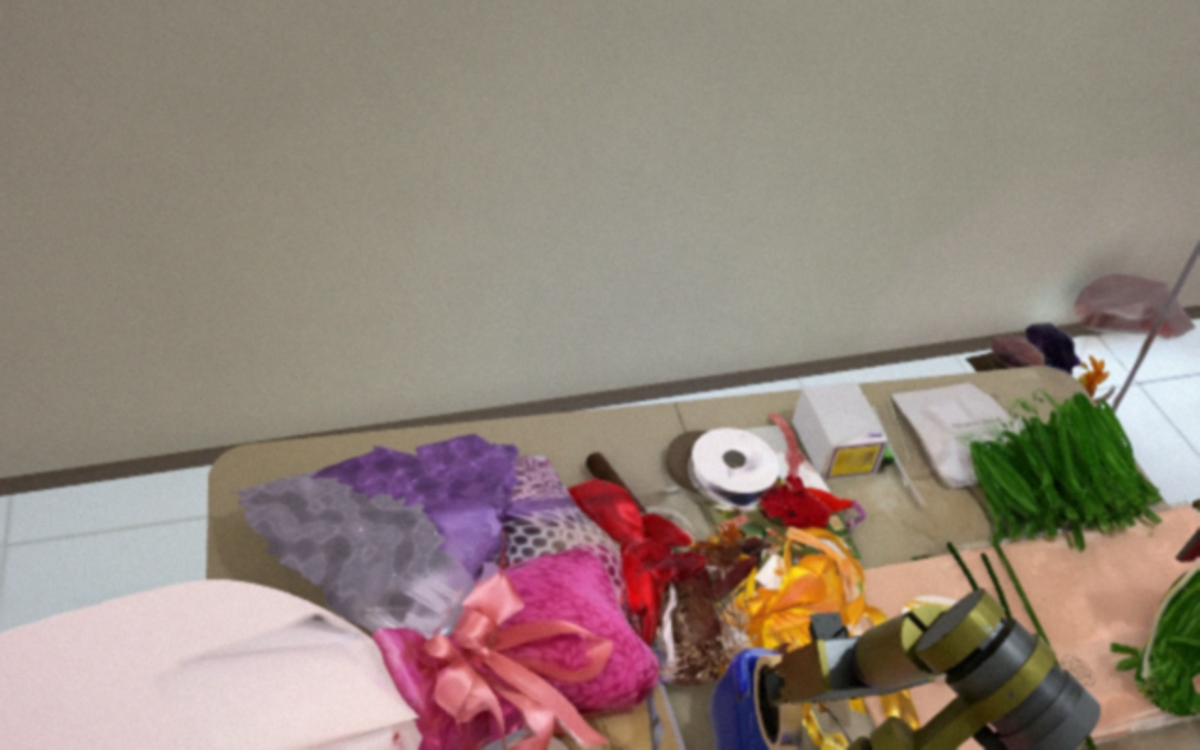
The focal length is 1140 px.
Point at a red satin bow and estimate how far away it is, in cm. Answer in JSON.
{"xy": [640, 557], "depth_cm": 134.9}
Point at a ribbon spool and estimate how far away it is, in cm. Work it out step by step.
Position in the image: (705, 450)
Edges: (693, 448), (772, 487)
Size in pixels = √((772 − 693)² + (487 − 448)²) = 88 px
Real size ≈ 11.5 cm
Distance = focal length × real size ÷ size in pixels = 1140 × 11.5 ÷ 88 = 149.0 cm
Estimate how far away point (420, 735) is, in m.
1.152
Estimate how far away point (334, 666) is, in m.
1.142
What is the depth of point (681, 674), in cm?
127.0
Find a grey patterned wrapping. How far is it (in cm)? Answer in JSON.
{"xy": [411, 535], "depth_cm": 128.9}
